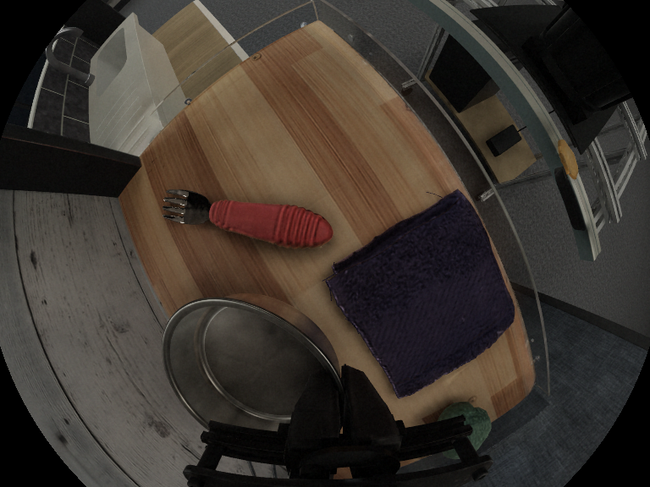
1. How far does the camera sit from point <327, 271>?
About 0.148 m from the camera.
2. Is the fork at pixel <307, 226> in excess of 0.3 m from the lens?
No.
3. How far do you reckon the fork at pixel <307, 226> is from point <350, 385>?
~0.087 m
